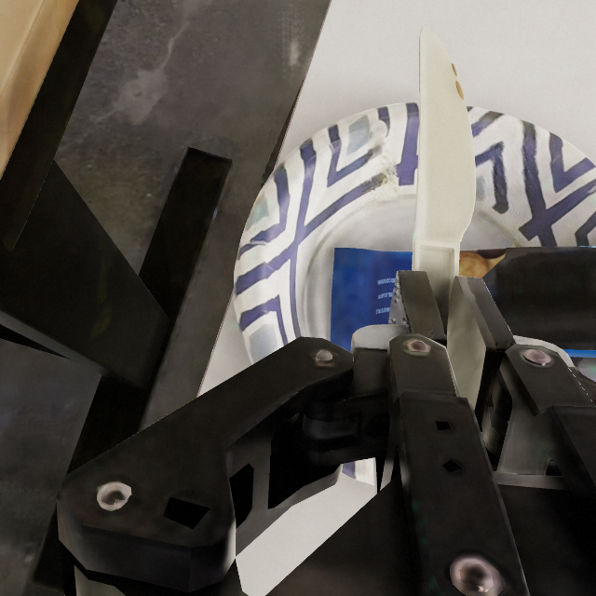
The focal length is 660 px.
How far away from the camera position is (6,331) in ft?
2.926

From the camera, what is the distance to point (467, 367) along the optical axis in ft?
0.489

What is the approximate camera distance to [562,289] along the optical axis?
23.3 centimetres

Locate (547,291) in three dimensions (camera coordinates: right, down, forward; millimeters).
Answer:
(88, -2, 234)

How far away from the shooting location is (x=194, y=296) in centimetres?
103.7

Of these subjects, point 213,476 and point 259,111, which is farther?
point 259,111

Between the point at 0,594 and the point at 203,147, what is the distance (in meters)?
0.734

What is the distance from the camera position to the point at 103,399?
2.874ft

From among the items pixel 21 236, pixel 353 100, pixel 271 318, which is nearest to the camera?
pixel 271 318

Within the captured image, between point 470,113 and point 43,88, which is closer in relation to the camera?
point 470,113

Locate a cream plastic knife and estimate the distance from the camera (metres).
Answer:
(447, 154), 0.181 metres

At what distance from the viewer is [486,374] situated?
0.136 metres

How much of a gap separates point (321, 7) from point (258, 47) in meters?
0.139

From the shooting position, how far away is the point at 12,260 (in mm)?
399

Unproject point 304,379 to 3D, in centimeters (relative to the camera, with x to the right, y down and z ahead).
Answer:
(0.1, 1.4, 11.4)

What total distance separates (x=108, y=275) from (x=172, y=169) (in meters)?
0.542

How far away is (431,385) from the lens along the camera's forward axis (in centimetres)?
11.4

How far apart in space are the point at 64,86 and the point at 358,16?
191 millimetres
